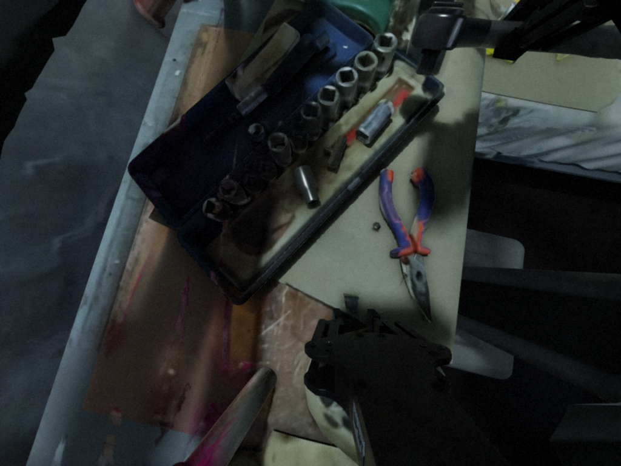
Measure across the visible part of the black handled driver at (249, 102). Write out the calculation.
Physical size ≈ 19.9 cm
Endpoints: (207, 144), (325, 30)
Apparent size = √((325 - 207)² + (144 - 30)²) = 164 px
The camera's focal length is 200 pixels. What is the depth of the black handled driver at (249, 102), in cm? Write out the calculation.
Distance = focal length · physical size / apparent size = 200 · 19.9 / 164 = 24.3 cm
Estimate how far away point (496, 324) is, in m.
0.408
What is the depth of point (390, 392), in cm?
8.9
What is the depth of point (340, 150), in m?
0.217
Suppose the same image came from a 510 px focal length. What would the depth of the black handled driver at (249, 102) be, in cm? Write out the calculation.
Distance = focal length · physical size / apparent size = 510 · 19.9 / 164 = 61.9 cm
